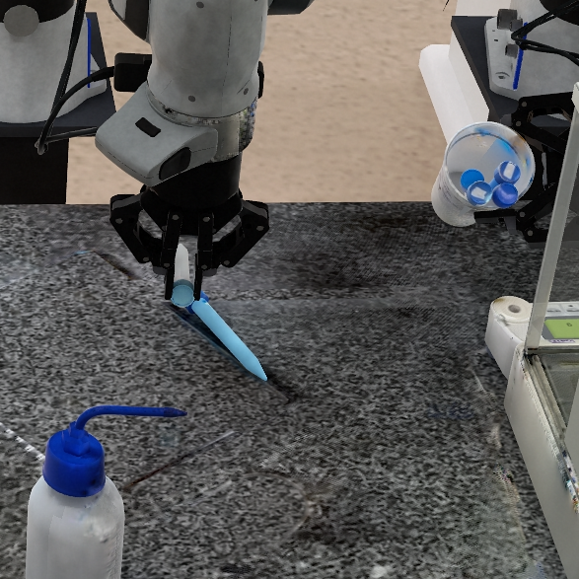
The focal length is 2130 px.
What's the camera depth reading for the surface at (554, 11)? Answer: around 6.7 feet
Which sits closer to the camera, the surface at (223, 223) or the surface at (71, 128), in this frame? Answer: the surface at (223, 223)
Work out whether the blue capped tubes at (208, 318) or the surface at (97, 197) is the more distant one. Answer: the surface at (97, 197)
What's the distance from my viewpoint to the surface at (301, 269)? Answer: around 6.6 feet
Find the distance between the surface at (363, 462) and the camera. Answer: around 5.9 feet
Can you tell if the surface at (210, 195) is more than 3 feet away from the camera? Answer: yes
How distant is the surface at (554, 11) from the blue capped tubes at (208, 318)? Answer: around 1.5 feet
